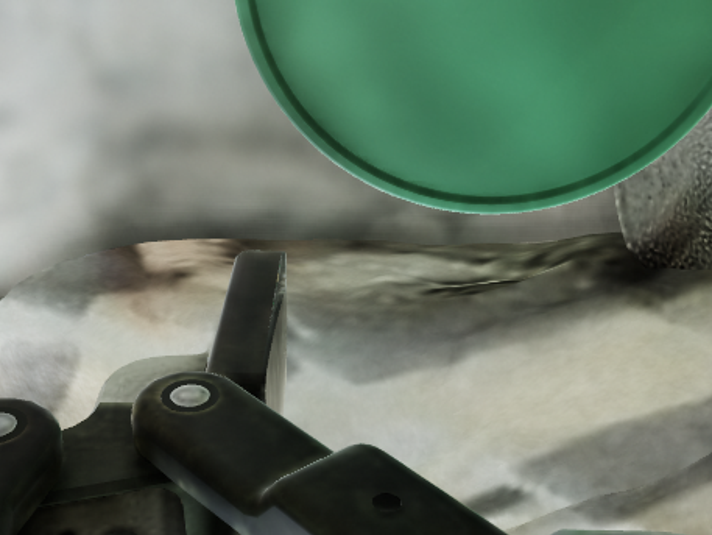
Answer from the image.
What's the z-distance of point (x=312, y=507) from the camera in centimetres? 8.7 cm
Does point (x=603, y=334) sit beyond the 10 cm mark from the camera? Yes
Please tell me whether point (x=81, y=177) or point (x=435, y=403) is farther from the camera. Point (x=81, y=177)
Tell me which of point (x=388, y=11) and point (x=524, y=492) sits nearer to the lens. Point (x=388, y=11)
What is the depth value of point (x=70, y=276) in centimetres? 26.4 cm
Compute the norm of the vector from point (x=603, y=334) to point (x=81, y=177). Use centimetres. 13.6 cm
